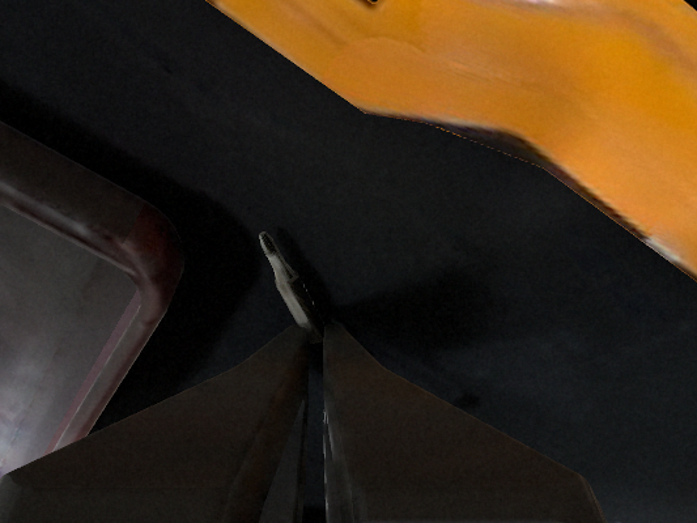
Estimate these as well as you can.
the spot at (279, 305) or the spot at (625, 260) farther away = spot at (279, 305)
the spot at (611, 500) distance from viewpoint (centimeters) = 15
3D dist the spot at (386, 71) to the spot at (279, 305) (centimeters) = 5
